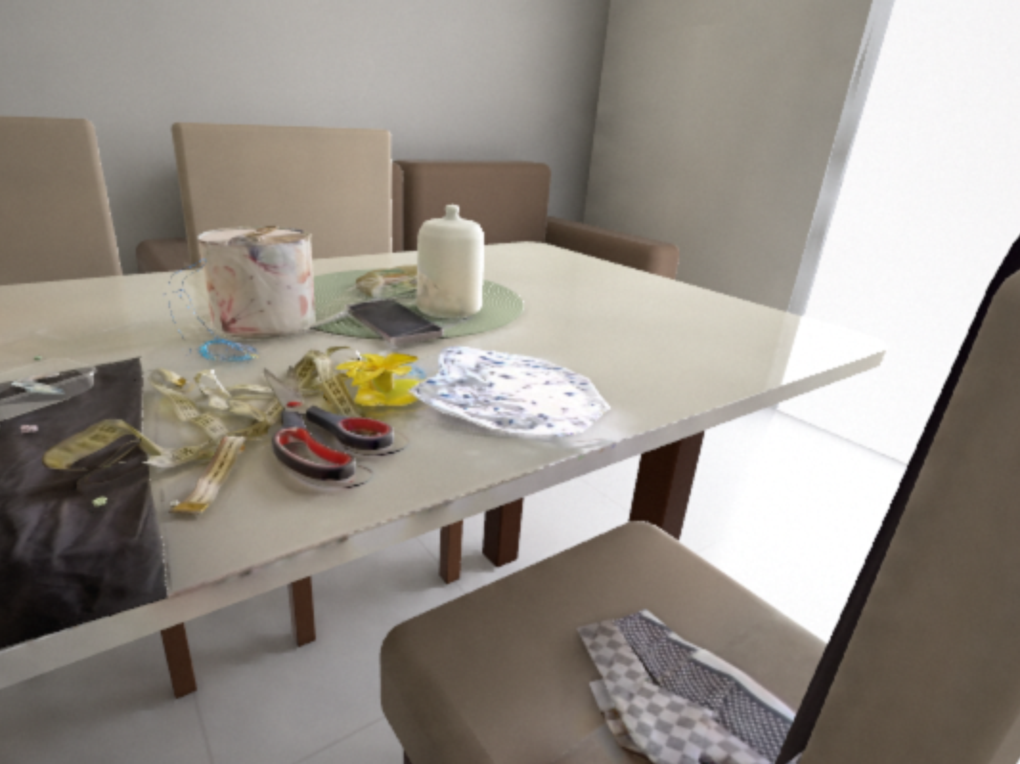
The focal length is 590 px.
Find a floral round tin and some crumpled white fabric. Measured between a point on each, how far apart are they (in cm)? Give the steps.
Floral round tin: pixel (240, 278), depth ~ 69.4 cm
Crumpled white fabric: pixel (477, 382), depth ~ 57.7 cm
Offset across the image ~ 30.0 cm
Depth offset = 69.4 - 57.7 = 11.7 cm
Straight-line distance = sqrt(offset across the image**2 + depth offset**2) = sqrt(30.0**2 + 11.7**2) = 32.2 cm
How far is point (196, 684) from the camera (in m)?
1.150
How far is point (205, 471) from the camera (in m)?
0.450
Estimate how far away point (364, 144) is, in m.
1.371
